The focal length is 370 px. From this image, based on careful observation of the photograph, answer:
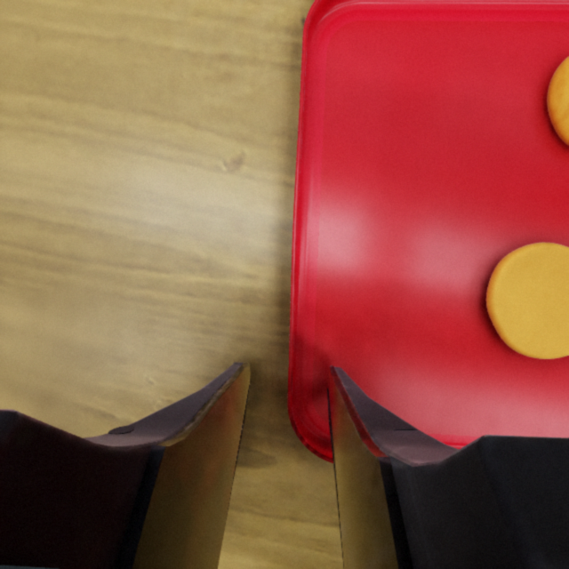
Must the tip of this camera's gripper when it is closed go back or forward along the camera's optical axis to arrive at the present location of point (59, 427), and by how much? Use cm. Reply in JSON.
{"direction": "forward", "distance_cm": 1.8}

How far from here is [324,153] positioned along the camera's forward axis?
150 mm

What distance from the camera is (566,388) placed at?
0.15m

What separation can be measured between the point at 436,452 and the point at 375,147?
0.12m

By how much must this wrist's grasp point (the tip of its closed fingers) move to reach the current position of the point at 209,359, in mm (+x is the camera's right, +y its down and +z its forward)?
(-33, 3, 15)

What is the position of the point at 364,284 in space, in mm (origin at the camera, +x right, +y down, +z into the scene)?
(33, 0, 150)

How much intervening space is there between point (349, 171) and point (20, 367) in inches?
6.45

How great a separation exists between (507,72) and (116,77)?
16.0 centimetres

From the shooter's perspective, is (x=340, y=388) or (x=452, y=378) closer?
(x=340, y=388)

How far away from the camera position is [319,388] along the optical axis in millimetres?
152

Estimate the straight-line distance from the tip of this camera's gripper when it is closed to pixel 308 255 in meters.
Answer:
0.04

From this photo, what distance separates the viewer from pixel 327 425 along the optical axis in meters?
0.15

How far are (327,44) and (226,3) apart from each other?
46 mm

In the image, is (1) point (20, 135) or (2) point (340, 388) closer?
(2) point (340, 388)

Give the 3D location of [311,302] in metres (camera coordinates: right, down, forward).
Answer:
(0.011, 0.008, 0.151)

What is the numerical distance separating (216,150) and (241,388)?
0.316ft

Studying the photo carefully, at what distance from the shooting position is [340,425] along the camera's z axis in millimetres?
106

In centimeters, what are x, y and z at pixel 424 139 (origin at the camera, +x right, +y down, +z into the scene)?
(5.6, -5.9, 14.8)

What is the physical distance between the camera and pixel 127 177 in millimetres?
155

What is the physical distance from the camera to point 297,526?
15.5cm

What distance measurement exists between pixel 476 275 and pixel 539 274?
21 millimetres

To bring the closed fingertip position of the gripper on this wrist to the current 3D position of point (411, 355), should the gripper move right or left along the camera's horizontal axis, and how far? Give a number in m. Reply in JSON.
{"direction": "right", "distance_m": 0.050}

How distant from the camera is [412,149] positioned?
148 mm

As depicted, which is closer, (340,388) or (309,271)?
(340,388)

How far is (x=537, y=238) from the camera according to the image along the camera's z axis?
147mm
